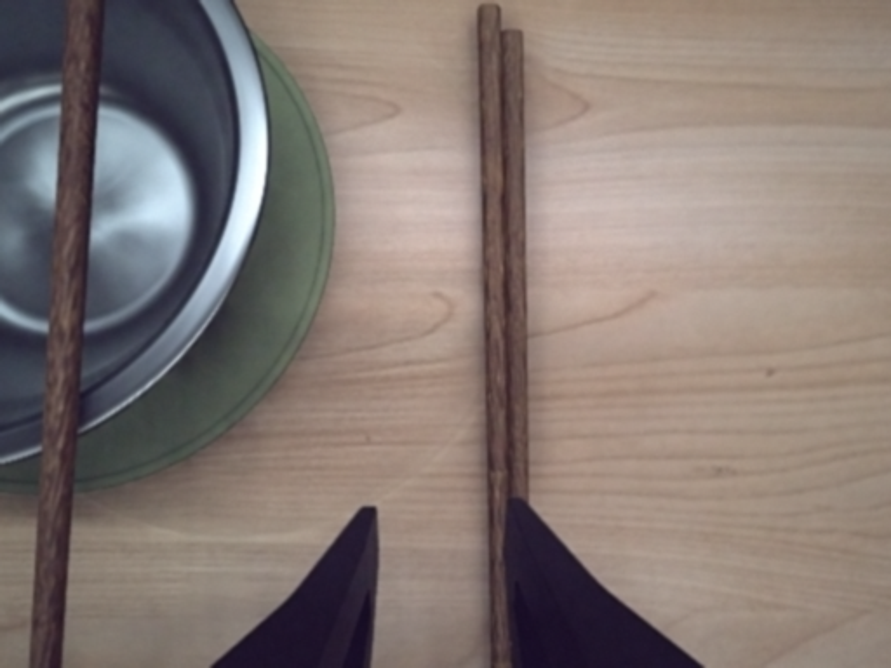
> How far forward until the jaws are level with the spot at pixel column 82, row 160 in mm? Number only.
35
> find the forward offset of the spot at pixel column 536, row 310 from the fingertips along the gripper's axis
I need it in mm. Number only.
75
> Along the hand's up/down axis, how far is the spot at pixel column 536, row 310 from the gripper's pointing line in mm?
15 up
